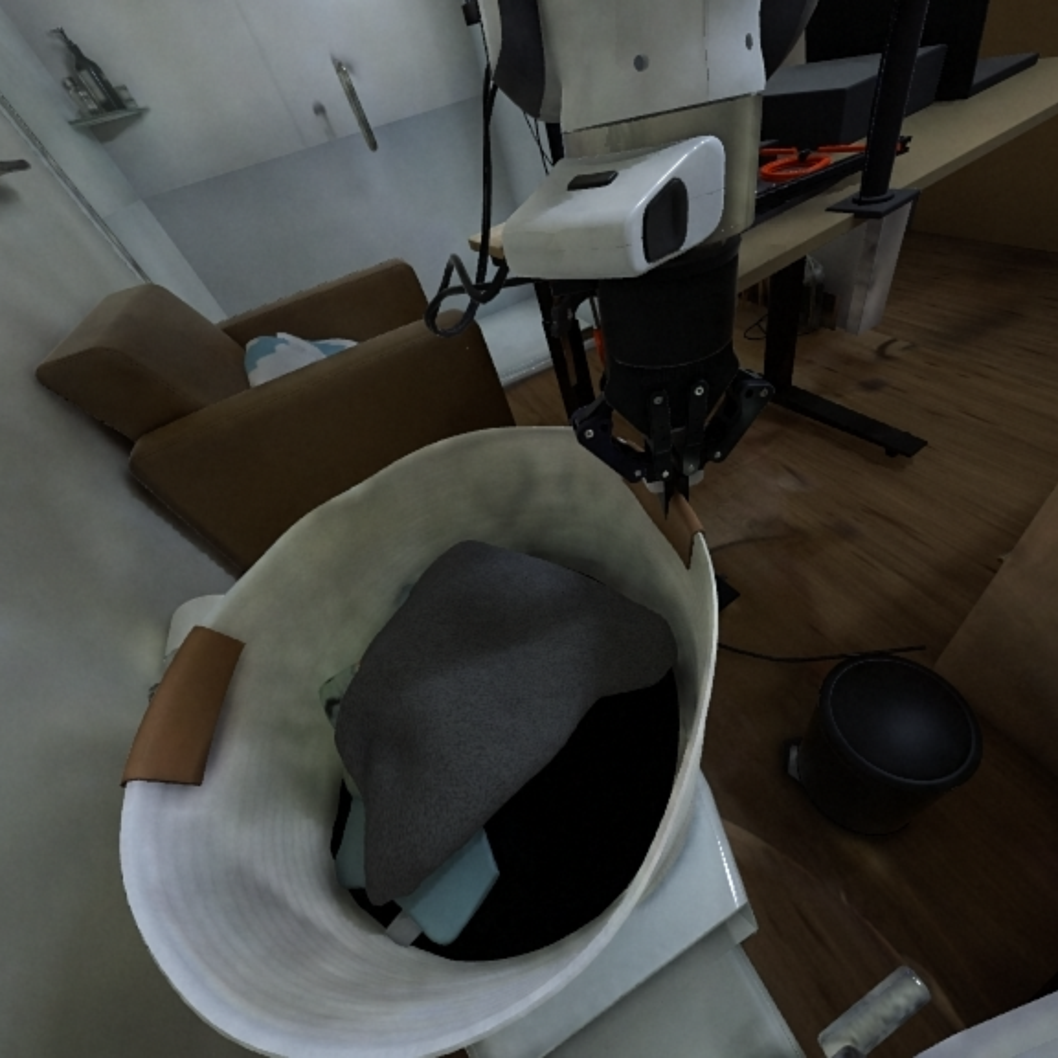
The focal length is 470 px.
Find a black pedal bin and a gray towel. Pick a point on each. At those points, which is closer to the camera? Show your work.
Black pedal bin: at (856, 761), depth ~ 65.7 cm
Gray towel: at (518, 673), depth ~ 36.6 cm
Comparison: 36.6 < 65.7
Answer: gray towel
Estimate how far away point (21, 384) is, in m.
0.782
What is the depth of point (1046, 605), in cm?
70.1
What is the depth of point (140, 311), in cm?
102.8
